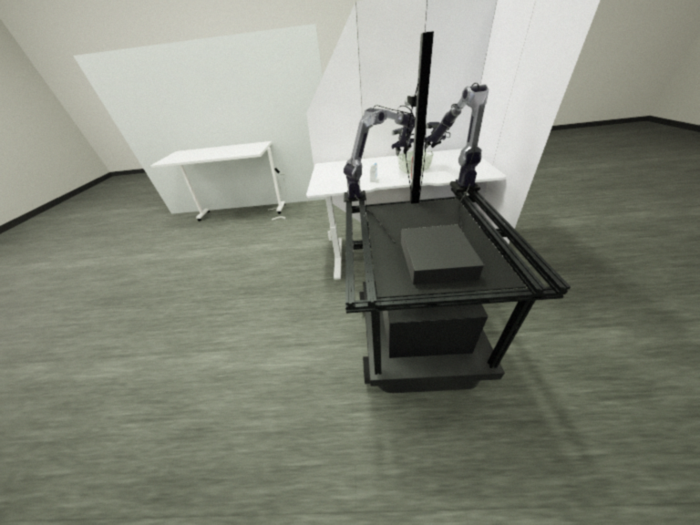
Say the depth of the spot at (659,485).
a: 329 mm
b: 952 mm
c: 560 mm
b
Compute the depth of the spot at (244,514) in camera coordinates.
a: 1000 mm
b: 1632 mm
a
Estimate the camera's range to the spot at (648,425).
a: 286 mm
b: 560 mm
c: 1096 mm
c
